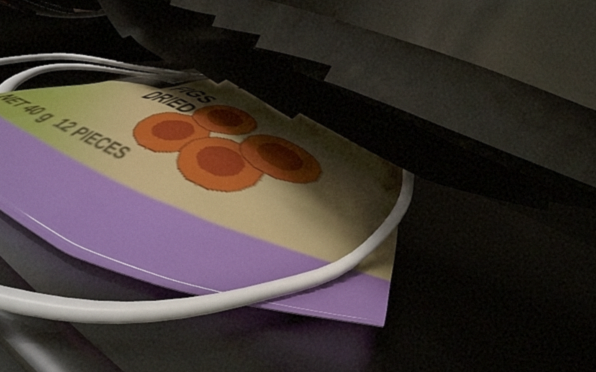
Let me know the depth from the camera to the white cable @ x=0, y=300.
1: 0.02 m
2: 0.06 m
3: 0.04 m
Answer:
2
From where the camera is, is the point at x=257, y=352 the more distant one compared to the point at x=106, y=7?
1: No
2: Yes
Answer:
1
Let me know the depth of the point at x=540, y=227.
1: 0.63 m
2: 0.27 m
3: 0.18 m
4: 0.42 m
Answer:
3
